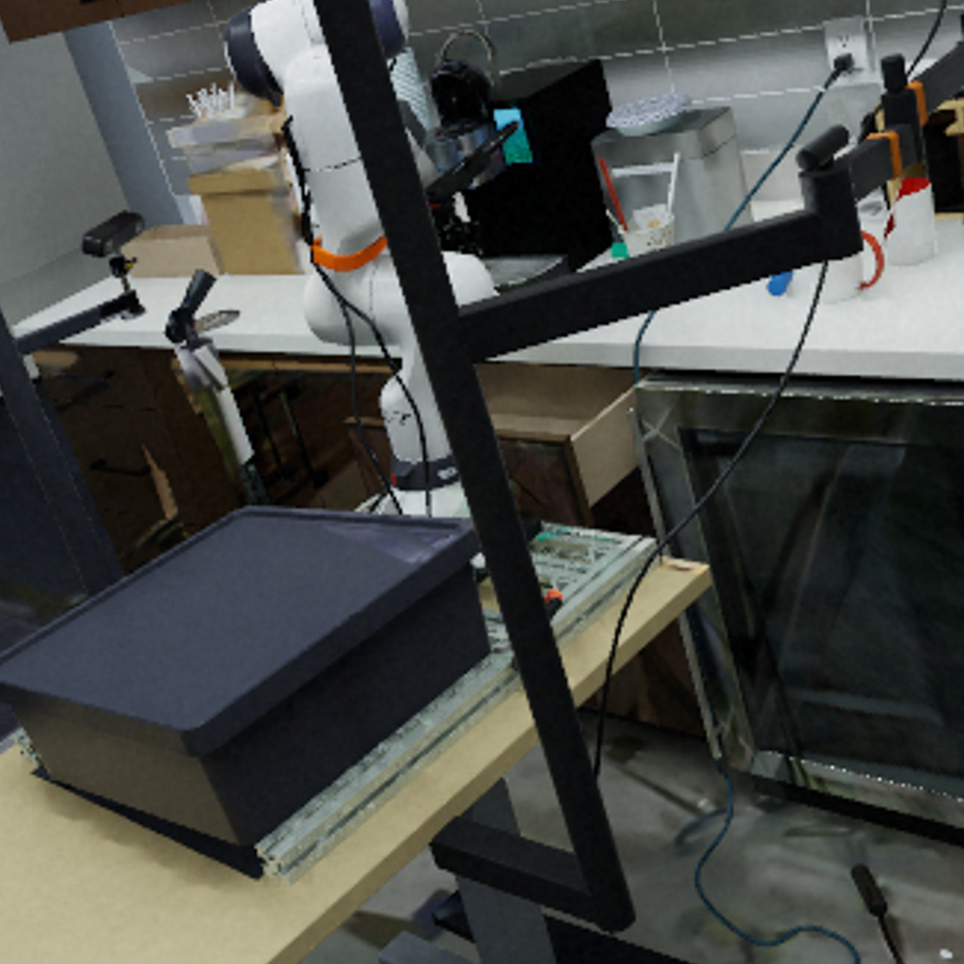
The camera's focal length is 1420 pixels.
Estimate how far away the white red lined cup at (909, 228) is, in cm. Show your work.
Real span ≈ 13.8 cm
Edge pixels: (909, 177), (909, 265)
Apparent span = 265 − 177 = 88 px
Depth = focal length × real span / apparent span = 1420 × 13.8 / 88 = 222.7 cm
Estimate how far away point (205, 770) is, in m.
1.33
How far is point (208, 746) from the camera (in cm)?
130.1
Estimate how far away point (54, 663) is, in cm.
157.1
